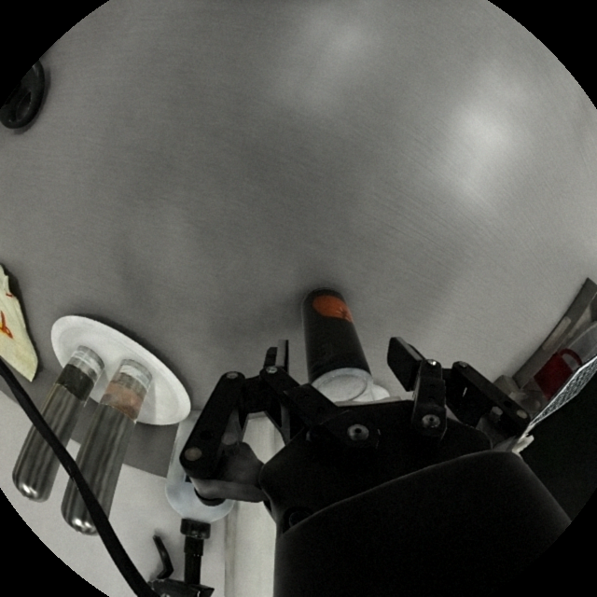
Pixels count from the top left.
the mill seen at (x=133, y=392) to the spot at pixel (x=482, y=474) straight line	30 cm.
camera-nearest of the mill seen at (x=133, y=392) and the small black container seen at (x=321, y=312)	The small black container.
dist the spot at pixel (x=56, y=300) to the small black container seen at (x=321, y=312)	32 cm.
camera proximity the spot at pixel (x=454, y=520) vs the spot at pixel (x=176, y=246)	The spot at pixel (x=454, y=520).
the spot at pixel (x=52, y=381) range from camera	27 cm.
depth at the spot at pixel (x=56, y=300)	20 cm.
distance from camera to the spot at pixel (x=482, y=474)	3 cm.
camera-to-spot at pixel (x=208, y=262) distance	19 cm.
